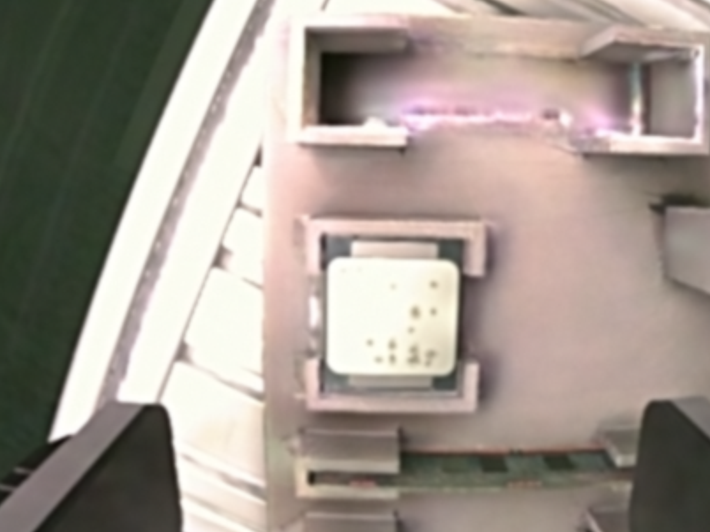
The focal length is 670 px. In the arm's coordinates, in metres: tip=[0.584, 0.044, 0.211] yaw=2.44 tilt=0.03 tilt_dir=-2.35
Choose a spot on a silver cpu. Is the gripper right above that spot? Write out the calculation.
Silver cpu: pixel (366, 288)
Spot straight below the gripper: (392, 280)
Error right in the image ≈ -0.008 m
Error up in the image ≈ -0.003 m
Image right, in the arm's axes = (cos(yaw), sin(yaw)) = (cos(2.44), sin(2.44)) = (-0.764, 0.645)
Image up, in the arm's axes = (-sin(yaw), cos(yaw)) = (-0.645, -0.764)
Move = error right × image right + error up × image up = -0.008 × (-0.764, 0.645) + (-0.003) × (-0.645, -0.764) = (0.008, -0.003) m
New position = tip + move = (0.584, 0.044) + (0.008, -0.003) = (0.592, 0.041) m
Distance to move = √(0.008² + (-0.003)²) = 0.009 m
Lined up (within 0.02 m)? 0.009 < 0.02, so yes
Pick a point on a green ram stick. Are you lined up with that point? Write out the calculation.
Green ram stick: pixel (562, 474)
Spot straight below the gripper: (392, 280)
Error right in the image ≈ 0.059 m
Error up in the image ≈ -0.069 m
Image right, in the arm's axes = (cos(yaw), sin(yaw)) = (cos(2.44), sin(2.44)) = (-0.764, 0.645)
Image up, in the arm's axes = (-sin(yaw), cos(yaw)) = (-0.645, -0.764)
Move = error right × image right + error up × image up = 0.059 × (-0.764, 0.645) + (-0.069) × (-0.645, -0.764) = (-0.001, 0.091) m
New position = tip + move = (0.584, 0.044) + (-0.001, 0.091) = (0.583, 0.135) m
Distance to move = √((-0.001)² + 0.091²) = 0.091 m
Lined up (within 0.02 m)? 0.091 ≥ 0.02, so no
